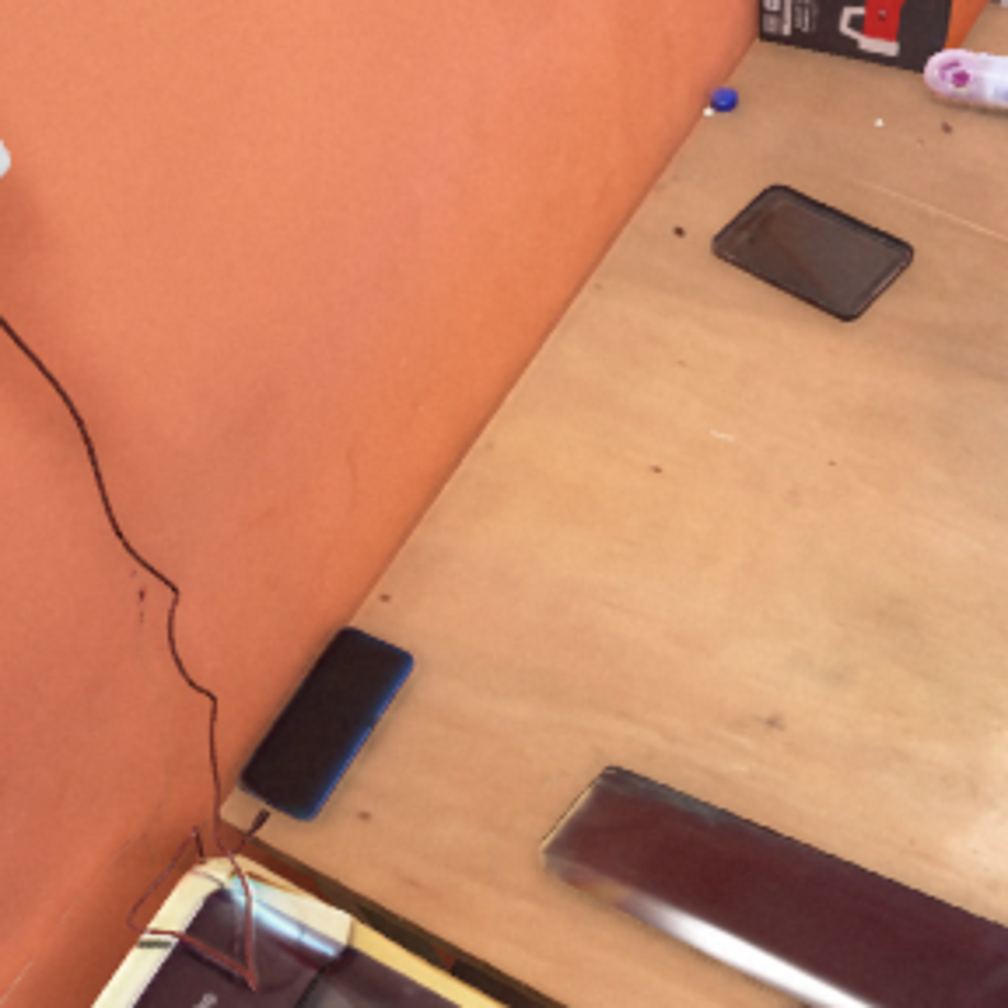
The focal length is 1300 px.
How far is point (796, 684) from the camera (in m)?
1.046
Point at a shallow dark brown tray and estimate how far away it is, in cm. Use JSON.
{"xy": [799, 236], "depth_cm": 133.0}
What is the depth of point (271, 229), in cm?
85.6
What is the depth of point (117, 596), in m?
0.846
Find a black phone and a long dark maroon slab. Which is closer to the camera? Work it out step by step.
Black phone: pixel (302, 757), depth ~ 105.1 cm
Long dark maroon slab: pixel (883, 953), depth ~ 90.2 cm
Compare the depths: 90.2 < 105.1
Closer to the camera: long dark maroon slab
